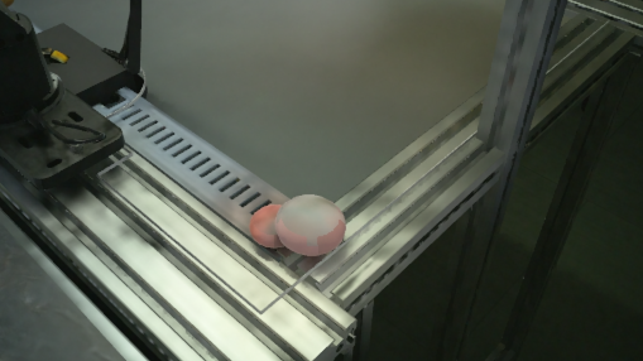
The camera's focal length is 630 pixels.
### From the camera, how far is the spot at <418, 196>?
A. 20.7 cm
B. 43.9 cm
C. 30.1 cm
B

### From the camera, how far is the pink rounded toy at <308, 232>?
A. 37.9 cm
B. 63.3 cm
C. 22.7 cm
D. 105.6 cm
A

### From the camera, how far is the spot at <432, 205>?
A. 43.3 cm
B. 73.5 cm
A

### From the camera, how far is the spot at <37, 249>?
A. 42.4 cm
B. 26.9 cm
A

